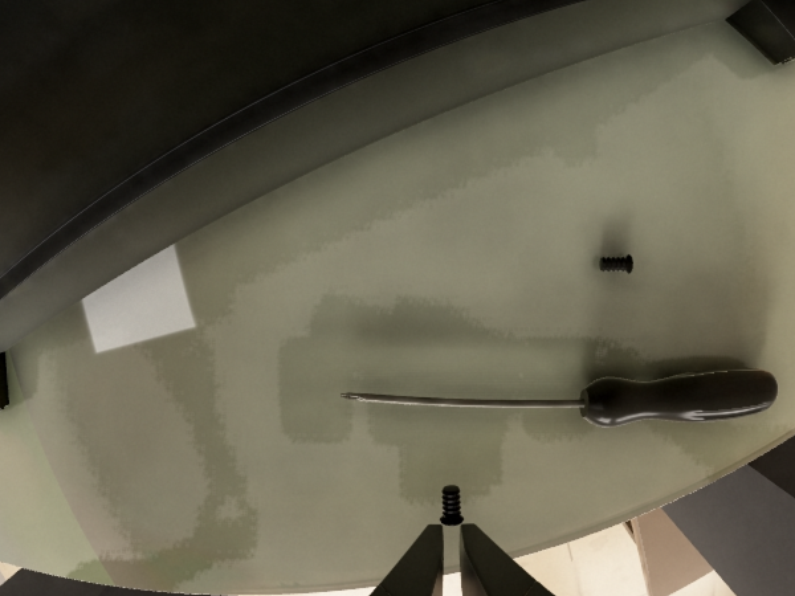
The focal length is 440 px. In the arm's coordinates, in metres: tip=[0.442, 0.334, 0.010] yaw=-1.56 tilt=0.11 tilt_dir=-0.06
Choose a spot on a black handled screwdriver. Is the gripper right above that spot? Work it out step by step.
Black handled screwdriver: at (683, 396)
Spot straight below the gripper: (448, 474)
Gap right in the image ≈ 0.074 m
Gap up in the image ≈ 0.029 m
Image right, in the arm's axes = (cos(yaw), sin(yaw)) = (cos(-1.56), sin(-1.56)) = (0.011, -1.000)
Image up, in the arm's axes = (-sin(yaw), cos(yaw)) = (1.000, 0.011)
Move = gap right · image right + gap up · image up = 0.074 · (0.011, -1.000) + 0.029 · (1.000, 0.011) = (0.030, -0.074) m
New position = tip + move = (0.442, 0.334) + (0.030, -0.074) = (0.472, 0.260) m
Length of the move = √(0.030² + (-0.074)²) = 0.080 m
Lined up (within 0.02 m)? 0.080 ≥ 0.02, so no
